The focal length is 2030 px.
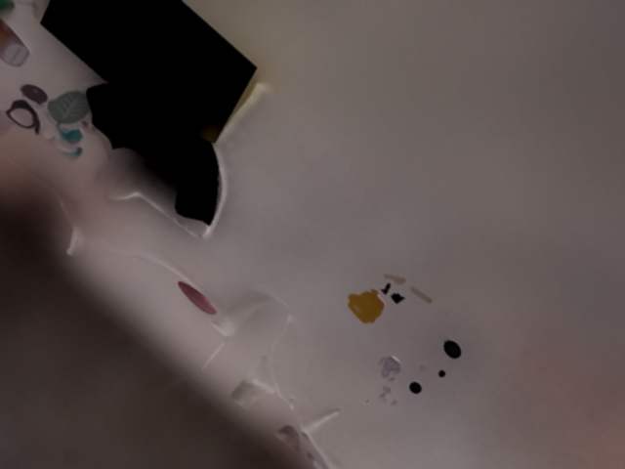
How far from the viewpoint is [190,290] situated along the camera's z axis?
389.5 centimetres

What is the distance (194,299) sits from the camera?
3897 mm

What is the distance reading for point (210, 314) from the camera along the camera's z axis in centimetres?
390.2

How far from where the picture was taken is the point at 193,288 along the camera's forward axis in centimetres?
389.5

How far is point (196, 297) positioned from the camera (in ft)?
12.779
